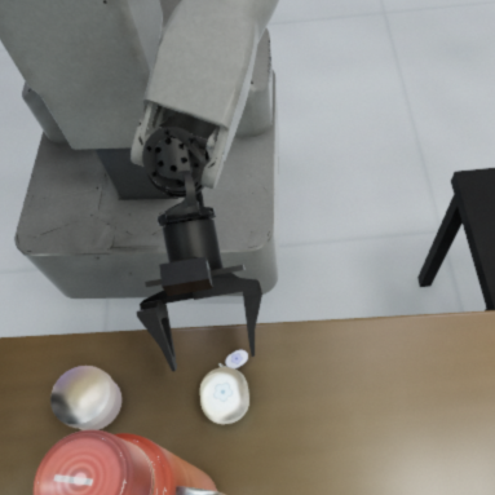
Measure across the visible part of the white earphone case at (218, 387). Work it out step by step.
Real span ≈ 5.5 cm
Edges: (200, 387), (247, 387)
Span in pixels = 247 - 200 = 47 px
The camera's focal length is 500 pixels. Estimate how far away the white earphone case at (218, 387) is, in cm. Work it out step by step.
Distance = focal length · real span / span in pixels = 500 · 5.5 / 47 = 58.5 cm
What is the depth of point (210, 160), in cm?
52.0
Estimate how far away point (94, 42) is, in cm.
65.0
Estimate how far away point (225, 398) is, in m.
0.567
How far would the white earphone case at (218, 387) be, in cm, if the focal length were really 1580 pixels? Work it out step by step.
Distance = focal length · real span / span in pixels = 1580 · 5.5 / 47 = 184.9 cm
